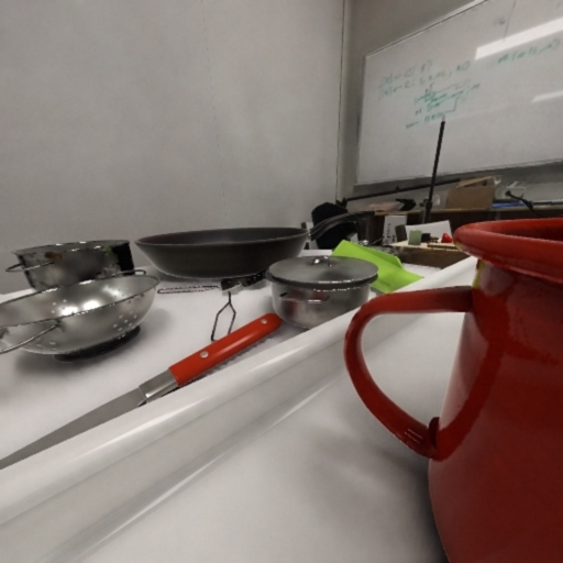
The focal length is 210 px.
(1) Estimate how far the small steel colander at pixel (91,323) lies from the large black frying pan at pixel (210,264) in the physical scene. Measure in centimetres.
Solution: 16.7
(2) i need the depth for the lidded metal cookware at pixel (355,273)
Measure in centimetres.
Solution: 17.2
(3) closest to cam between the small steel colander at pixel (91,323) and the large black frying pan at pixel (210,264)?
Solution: small steel colander
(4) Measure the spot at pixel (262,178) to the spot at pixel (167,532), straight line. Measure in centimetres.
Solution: 126.4
